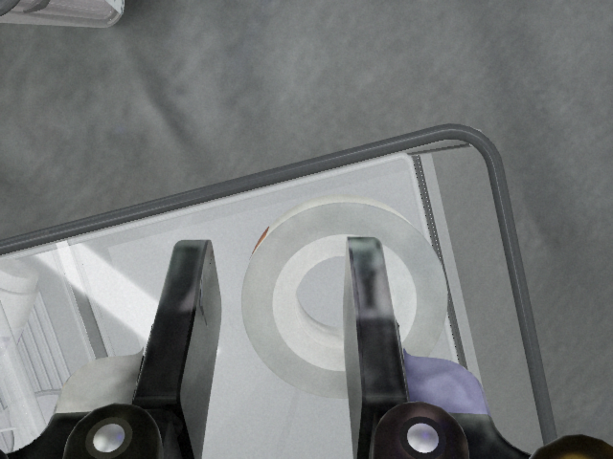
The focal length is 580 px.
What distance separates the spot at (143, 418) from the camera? About 0.08 m.
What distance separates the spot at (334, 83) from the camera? About 0.16 m.
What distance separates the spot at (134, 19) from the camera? About 0.16 m.
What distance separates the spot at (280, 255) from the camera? About 0.15 m.
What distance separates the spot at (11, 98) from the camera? About 0.16 m.
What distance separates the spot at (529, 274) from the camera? About 0.17 m.
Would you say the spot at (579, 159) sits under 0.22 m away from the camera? Yes.
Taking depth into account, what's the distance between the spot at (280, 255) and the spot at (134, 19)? About 0.08 m.
